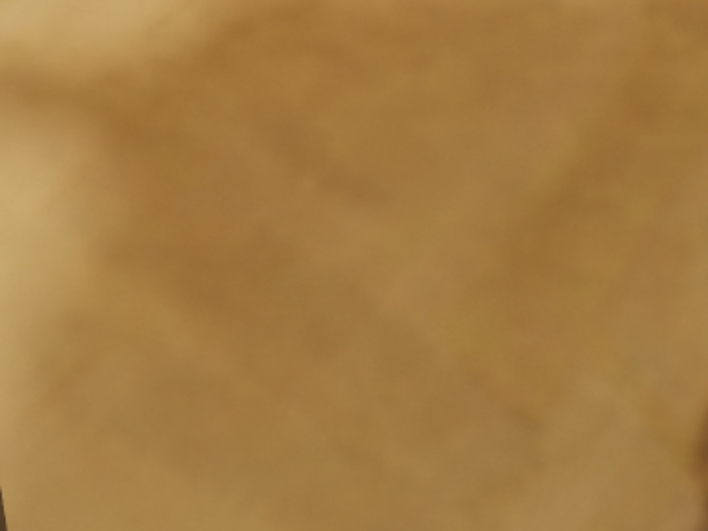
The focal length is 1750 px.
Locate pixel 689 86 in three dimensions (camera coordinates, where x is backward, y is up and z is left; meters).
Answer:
(-0.441, 0.046, -0.085)

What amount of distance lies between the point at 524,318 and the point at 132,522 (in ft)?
0.330

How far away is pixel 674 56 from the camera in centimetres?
45.4

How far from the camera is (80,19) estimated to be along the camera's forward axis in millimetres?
393

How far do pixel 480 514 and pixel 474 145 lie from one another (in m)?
0.123

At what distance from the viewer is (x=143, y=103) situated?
1.215 feet

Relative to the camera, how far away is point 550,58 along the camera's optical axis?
1.428 feet

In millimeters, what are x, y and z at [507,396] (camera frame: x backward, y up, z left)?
(-316, -24, -28)

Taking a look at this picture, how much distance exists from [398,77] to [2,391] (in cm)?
15.2

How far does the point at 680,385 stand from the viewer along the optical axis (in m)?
0.332

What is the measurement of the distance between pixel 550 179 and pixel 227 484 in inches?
5.28

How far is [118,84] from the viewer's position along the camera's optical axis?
0.374m

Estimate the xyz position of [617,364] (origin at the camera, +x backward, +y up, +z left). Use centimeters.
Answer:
(-33.2, -1.9, -5.0)

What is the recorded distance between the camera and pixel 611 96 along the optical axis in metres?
0.426

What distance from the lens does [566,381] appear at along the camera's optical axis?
0.324 meters

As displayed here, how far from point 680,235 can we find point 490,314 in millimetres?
64

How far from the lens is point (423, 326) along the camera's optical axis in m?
0.328

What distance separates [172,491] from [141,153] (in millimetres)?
99
